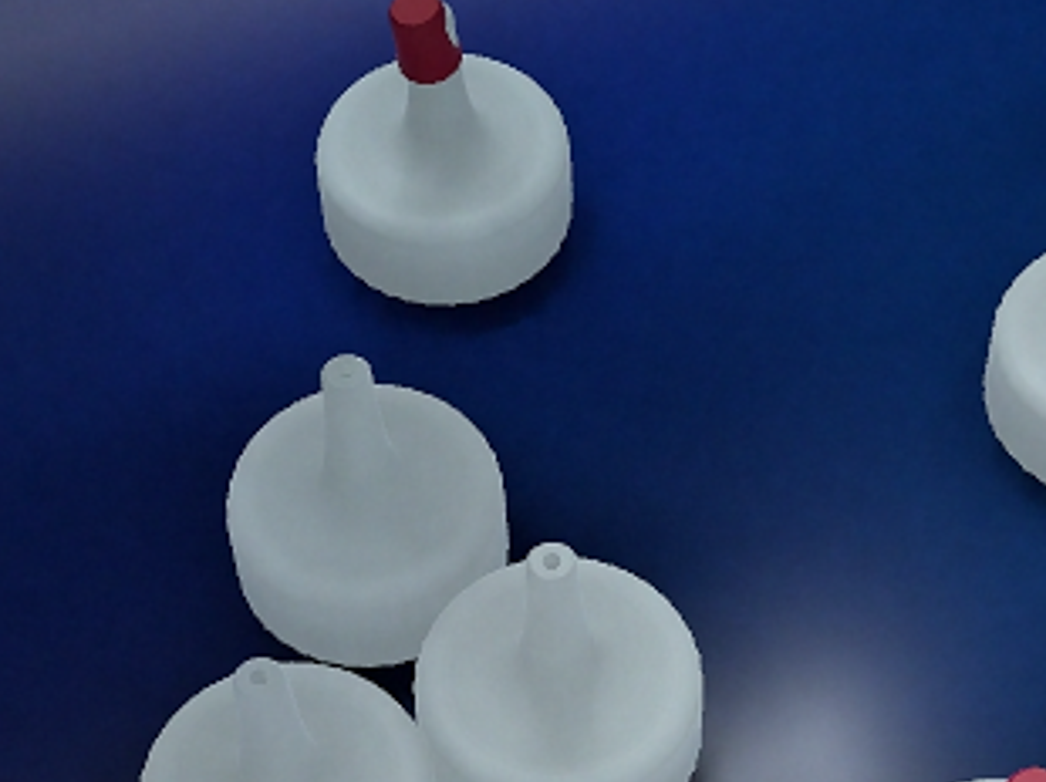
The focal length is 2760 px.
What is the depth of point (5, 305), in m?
0.36
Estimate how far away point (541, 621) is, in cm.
29.8
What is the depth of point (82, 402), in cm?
35.1
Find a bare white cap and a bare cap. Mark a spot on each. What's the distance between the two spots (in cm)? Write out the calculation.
Bare white cap: pixel (571, 689), depth ≈ 30.7 cm
Bare cap: pixel (345, 517), depth ≈ 32.1 cm
Offset across the image ≈ 3.3 cm
Depth offset = 32.1 - 30.7 = 1.4 cm
Straight-line distance = √(offset across the image² + depth offset²) = √(3.3² + 1.4²) = 3.6 cm
